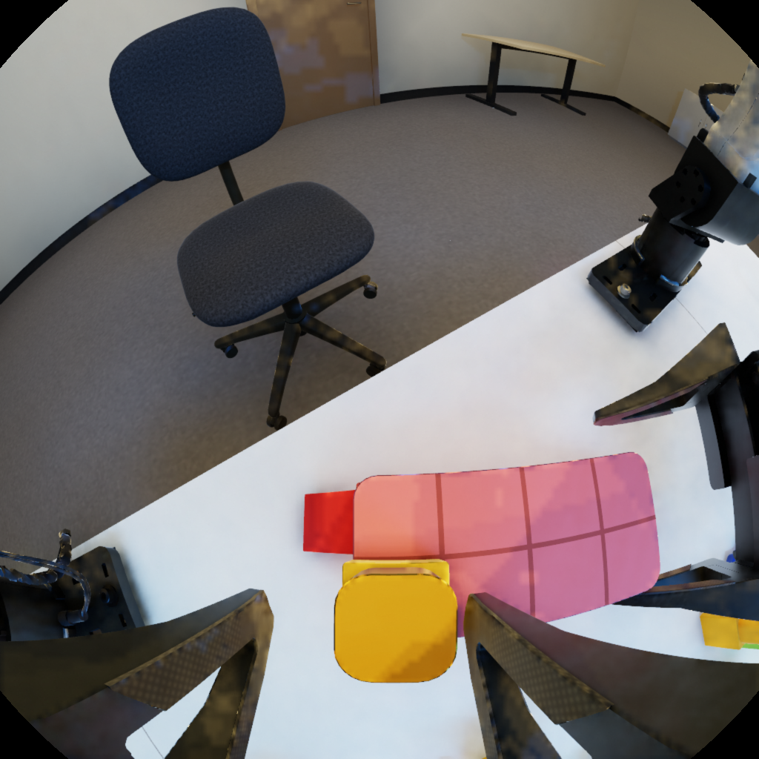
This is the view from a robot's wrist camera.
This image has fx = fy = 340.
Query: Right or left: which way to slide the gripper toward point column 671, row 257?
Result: Looks like right.
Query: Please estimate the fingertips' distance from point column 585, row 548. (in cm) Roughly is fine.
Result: I estimate 8 centimetres.
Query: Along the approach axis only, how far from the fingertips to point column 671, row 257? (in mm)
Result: About 140 millimetres along the axis.
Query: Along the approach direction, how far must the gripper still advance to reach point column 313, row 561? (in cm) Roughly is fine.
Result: 9 centimetres along the approach axis.
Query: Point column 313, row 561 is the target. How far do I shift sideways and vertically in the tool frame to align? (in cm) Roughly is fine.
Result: You'd move 3 centimetres to the left and 4 centimetres down.
